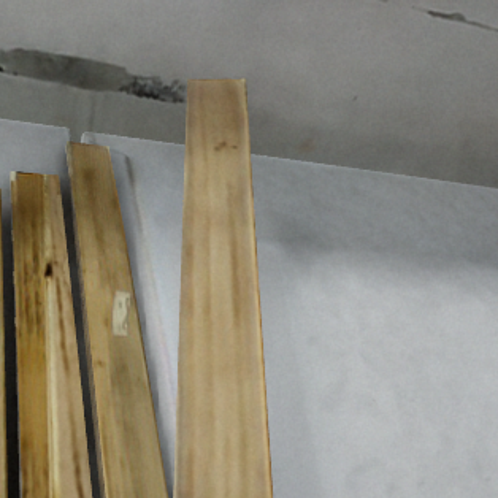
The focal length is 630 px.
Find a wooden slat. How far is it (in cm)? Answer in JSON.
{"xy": [134, 424], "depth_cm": 32.6}
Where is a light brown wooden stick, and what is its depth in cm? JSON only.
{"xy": [213, 462], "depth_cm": 20.7}
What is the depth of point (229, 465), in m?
0.206
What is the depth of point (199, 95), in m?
0.331
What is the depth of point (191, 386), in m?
0.224
